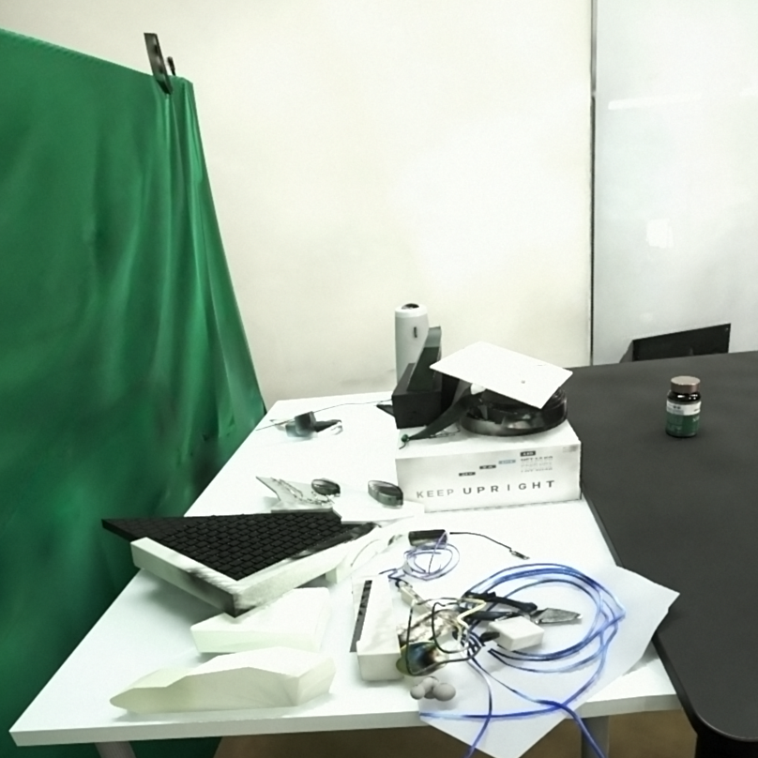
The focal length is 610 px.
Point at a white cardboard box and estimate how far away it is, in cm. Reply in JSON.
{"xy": [431, 477], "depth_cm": 109.7}
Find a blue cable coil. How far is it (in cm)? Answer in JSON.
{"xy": [576, 646], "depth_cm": 77.0}
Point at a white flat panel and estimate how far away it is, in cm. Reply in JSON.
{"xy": [540, 379], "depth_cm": 119.3}
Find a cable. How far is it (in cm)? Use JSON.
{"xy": [397, 584], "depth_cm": 91.6}
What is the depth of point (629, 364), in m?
1.751
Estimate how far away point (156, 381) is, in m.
1.285
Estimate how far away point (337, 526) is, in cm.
100.9
